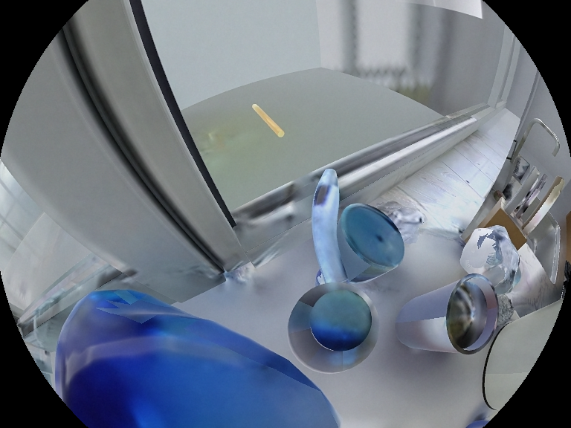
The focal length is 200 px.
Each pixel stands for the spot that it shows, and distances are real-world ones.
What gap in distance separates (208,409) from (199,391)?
1.4cm

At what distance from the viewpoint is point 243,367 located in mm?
112

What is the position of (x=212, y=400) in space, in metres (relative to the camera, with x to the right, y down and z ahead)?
(-0.047, 0.120, 0.084)

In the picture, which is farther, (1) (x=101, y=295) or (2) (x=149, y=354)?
(1) (x=101, y=295)

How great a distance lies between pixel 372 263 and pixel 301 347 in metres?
0.121

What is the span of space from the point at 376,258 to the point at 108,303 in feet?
0.928

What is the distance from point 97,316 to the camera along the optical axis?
0.106m

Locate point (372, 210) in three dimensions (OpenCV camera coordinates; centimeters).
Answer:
(11.1, -0.4, 24.2)

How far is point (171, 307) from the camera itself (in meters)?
0.174

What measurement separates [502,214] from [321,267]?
326 mm

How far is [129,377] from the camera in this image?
72mm

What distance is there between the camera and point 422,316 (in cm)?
13.3

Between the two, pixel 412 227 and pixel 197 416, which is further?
pixel 412 227

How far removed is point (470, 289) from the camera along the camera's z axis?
0.377 ft

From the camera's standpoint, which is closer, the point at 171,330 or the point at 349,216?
the point at 171,330

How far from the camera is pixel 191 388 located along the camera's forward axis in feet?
0.279

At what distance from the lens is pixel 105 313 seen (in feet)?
0.367
